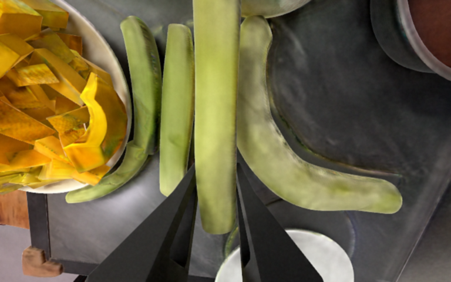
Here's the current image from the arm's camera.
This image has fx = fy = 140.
Question: From fingertips to the long curved green gourd near (x=359, y=195), what's the distance? Answer in metres. Digits only.
Answer: 0.169

